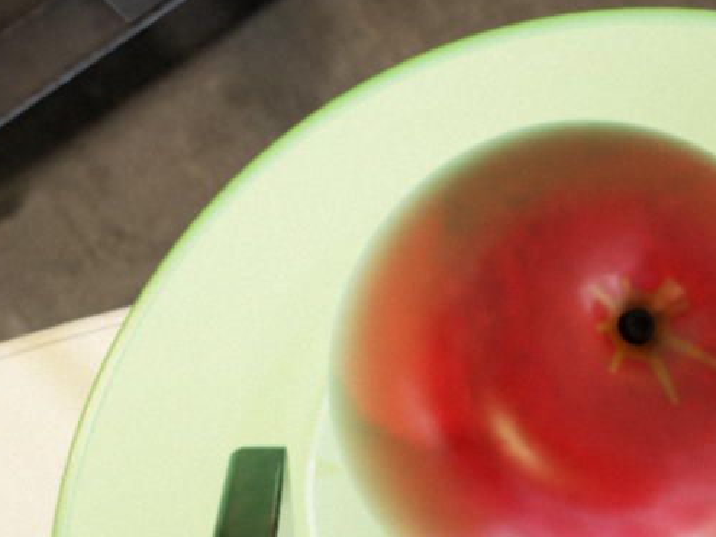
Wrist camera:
Q1. Say the depth of pixel <421, 394>. In cm, please. Digits only.
A1. 16.7

Q2. Now find how far pixel <58, 394> is from pixel <421, 394>. In cm, please. Digits only.
A2. 10.2

Q3. Report the depth value at the red apple at <642, 309>. In cm, please. Digits only.
A3. 17.1

Q4. What distance is pixel <405, 216> from the camera at? In cm, please. Digits only.
A4. 18.0

